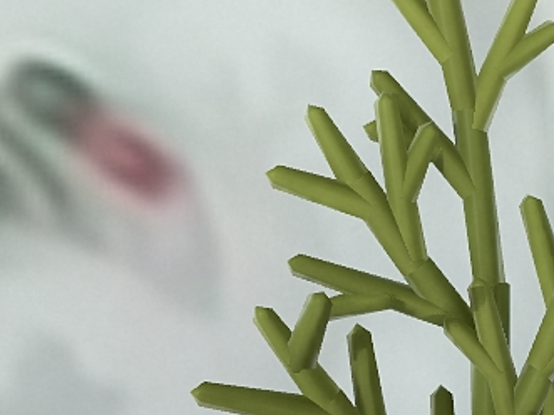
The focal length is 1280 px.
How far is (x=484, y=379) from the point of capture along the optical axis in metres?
0.092

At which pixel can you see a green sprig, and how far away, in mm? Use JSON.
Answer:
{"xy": [467, 163], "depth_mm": 91}

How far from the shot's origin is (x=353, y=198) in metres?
0.090

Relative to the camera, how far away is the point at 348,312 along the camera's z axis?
9.3cm

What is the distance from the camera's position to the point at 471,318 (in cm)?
9.2

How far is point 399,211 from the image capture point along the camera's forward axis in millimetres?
90

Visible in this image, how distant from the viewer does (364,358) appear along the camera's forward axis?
0.287ft

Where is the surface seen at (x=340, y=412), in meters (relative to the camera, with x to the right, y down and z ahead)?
(0.004, 0.014, 0.087)

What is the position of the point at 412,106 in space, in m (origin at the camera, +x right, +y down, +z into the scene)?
(0.010, -0.007, 0.091)

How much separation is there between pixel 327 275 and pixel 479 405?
0.048 ft

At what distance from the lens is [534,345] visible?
0.089 m

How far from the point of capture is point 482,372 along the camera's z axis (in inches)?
3.58
